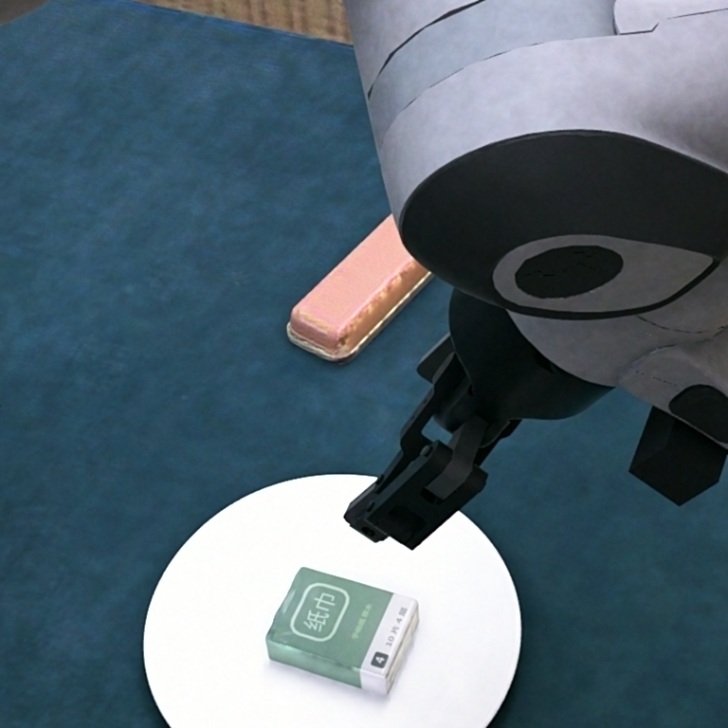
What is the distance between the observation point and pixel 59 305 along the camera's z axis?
3.542 feet

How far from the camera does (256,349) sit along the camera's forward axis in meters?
1.04

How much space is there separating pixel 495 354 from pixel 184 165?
60.9 centimetres

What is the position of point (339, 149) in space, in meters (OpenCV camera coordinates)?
(-0.018, -0.159, 1.174)

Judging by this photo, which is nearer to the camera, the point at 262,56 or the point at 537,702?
the point at 537,702

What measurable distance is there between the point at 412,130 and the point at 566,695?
47.8 cm

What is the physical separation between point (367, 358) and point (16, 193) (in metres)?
0.31

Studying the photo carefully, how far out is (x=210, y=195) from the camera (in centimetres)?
114.7

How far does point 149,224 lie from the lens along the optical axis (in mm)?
1130

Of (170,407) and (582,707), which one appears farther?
(170,407)

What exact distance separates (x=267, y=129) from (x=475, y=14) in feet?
2.46

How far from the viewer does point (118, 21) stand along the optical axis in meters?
1.30

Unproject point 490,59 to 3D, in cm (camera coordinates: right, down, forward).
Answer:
(3.6, -8.6, 44.9)

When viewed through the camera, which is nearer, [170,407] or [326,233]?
[170,407]

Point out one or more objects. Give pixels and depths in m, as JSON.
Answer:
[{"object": "pink long case", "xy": [339, 298], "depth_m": 1.035}]

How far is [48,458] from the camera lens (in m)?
0.99

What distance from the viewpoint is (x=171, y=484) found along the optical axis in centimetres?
97.0

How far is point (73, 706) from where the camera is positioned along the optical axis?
2.854ft
